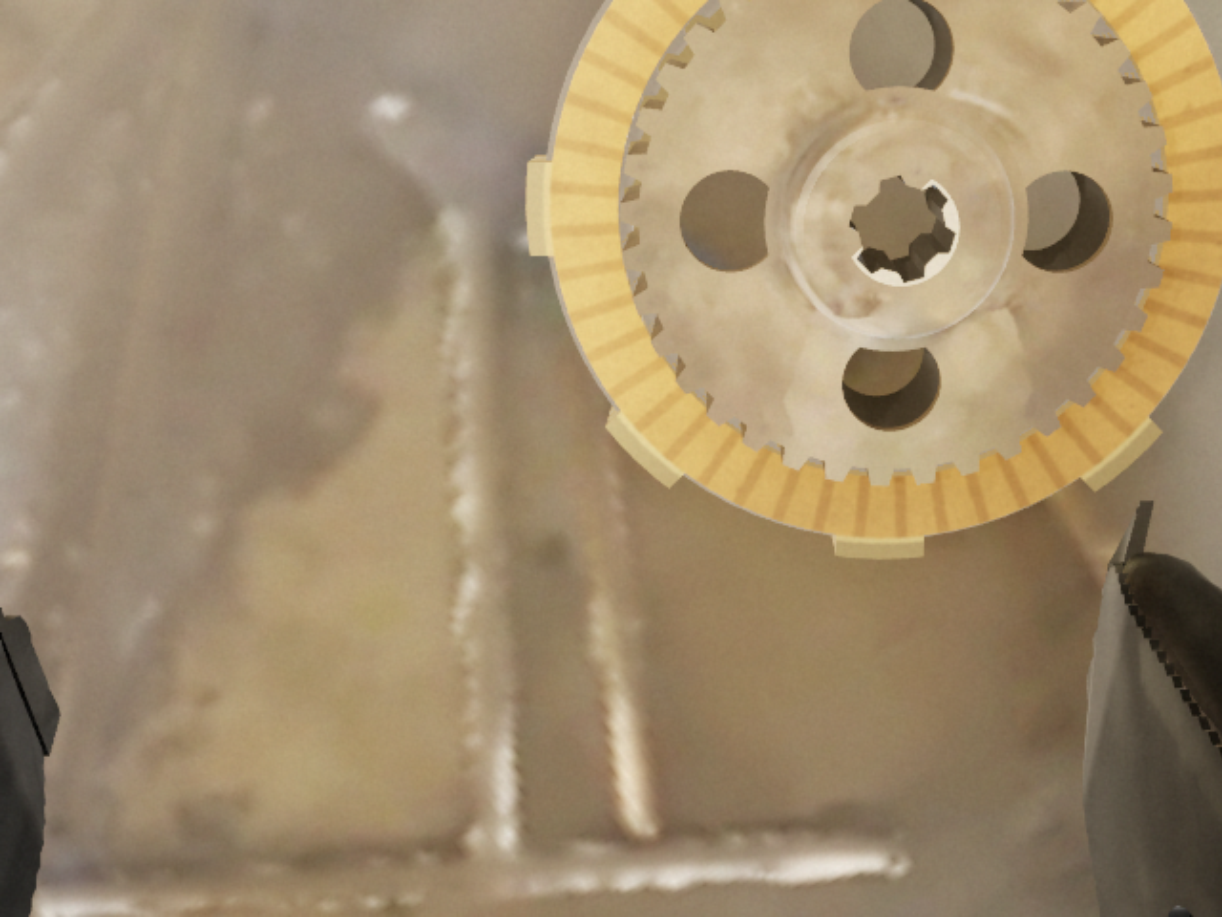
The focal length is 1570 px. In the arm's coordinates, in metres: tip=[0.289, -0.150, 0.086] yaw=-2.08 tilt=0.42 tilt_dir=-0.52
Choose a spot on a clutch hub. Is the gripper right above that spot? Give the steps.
Clutch hub: at (778, 69)
Spot straight below the gripper: (669, 232)
Error right in the image ~ 0.018 m
Error up in the image ~ 0.026 m
Image right, in the arm's axes = (cos(yaw), sin(yaw)) = (cos(-2.08), sin(-2.08)) = (-0.487, -0.873)
Image up, in the arm's axes = (-sin(yaw), cos(yaw)) = (0.873, -0.487)
Move = error right * image right + error up * image up = 0.018 * (-0.487, -0.873) + 0.026 * (0.873, -0.487) = (0.014, -0.028) m
Goal = tip + move = (0.289, -0.150) + (0.014, -0.028) = (0.303, -0.178) m
Length of the move = sqrt(0.014**2 + (-0.028)**2) = 0.031 m
Lined up (within 0.02 m)? 0.031 >= 0.02, so no
